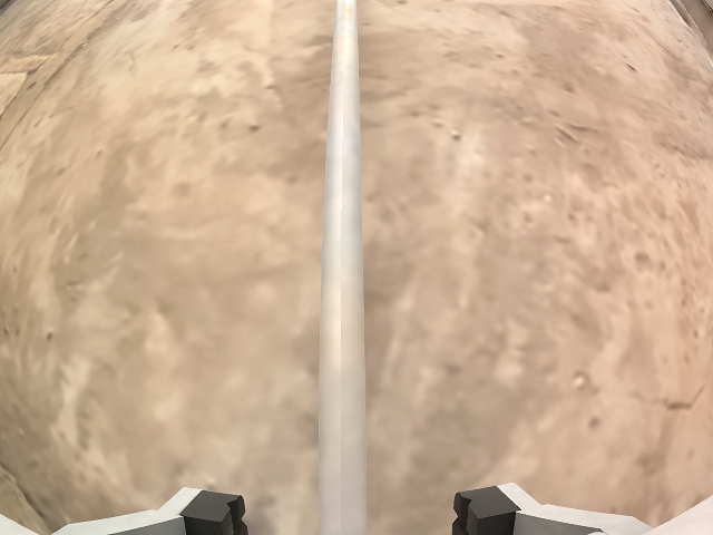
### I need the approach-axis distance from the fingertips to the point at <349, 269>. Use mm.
about 8 mm

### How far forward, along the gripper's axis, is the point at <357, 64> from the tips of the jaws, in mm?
about 33 mm

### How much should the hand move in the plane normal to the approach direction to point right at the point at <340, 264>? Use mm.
2 mm to the left; 64 mm up

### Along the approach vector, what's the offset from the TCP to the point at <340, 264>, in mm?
about 8 mm

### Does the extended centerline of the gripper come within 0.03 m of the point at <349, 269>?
no

